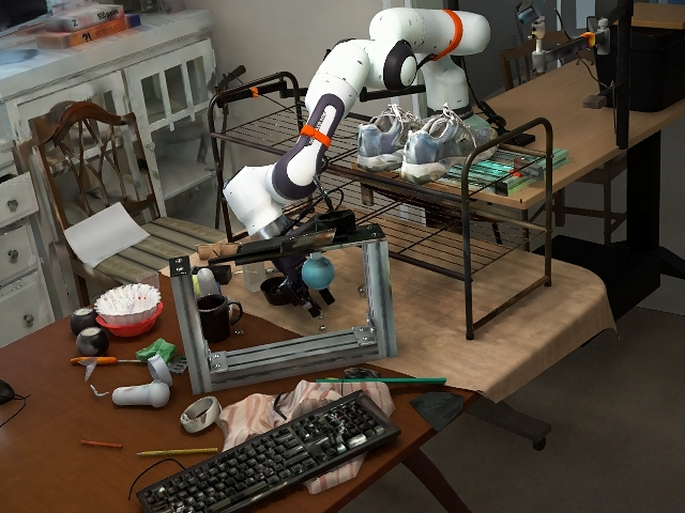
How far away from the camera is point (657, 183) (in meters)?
3.524

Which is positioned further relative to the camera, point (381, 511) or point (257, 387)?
point (381, 511)

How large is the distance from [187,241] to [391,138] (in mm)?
1554

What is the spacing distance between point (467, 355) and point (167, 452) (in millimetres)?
625

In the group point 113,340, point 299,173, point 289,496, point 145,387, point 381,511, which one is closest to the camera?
point 289,496

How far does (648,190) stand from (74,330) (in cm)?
215.7

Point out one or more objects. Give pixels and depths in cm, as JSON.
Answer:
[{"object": "wooden chair", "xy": [151, 250], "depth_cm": 345.3}, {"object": "black keyboard", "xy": [233, 467], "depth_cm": 168.6}, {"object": "shoe rack", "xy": [367, 176], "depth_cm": 209.6}, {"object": "sneaker", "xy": [452, 137], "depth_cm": 203.4}]

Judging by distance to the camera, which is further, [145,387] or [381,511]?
[381,511]

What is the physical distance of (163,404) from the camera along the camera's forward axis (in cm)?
194.3

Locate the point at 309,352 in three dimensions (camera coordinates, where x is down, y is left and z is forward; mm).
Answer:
(193, 66, 2005)

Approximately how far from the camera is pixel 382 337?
6.578ft

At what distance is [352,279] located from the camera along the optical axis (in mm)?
2371

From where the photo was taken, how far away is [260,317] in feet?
7.363

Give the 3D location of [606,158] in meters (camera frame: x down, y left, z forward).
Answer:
(-0.268, -0.723, 2.726)

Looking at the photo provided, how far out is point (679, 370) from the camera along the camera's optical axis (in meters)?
3.250

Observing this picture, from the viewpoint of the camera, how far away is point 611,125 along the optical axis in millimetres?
2926

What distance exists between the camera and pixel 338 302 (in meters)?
2.269

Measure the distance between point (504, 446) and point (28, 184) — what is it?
181.7cm
